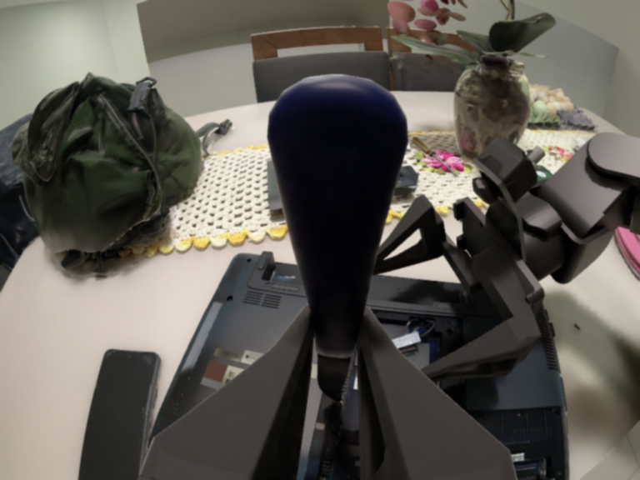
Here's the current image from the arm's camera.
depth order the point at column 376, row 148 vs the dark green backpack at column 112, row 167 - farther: dark green backpack at column 112, row 167
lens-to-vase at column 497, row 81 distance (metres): 0.382
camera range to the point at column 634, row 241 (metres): 0.299
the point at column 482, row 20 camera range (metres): 1.173
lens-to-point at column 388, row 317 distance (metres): 0.254
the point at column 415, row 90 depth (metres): 0.897
